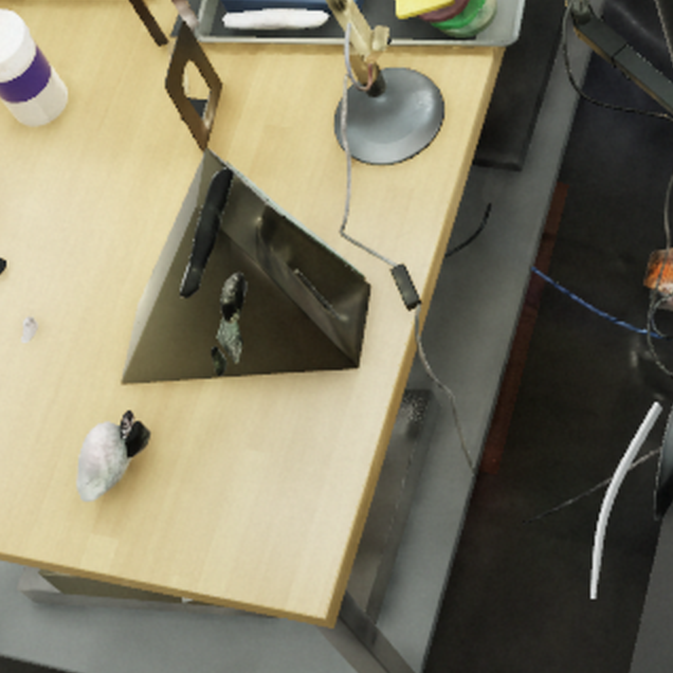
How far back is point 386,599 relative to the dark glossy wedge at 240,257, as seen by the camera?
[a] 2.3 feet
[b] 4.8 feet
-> [a] 2.3 feet
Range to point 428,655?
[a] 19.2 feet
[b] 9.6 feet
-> [b] 9.6 feet
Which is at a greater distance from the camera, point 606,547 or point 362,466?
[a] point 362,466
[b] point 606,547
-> [b] point 606,547
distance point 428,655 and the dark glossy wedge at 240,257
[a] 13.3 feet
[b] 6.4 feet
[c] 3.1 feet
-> [c] 3.1 feet
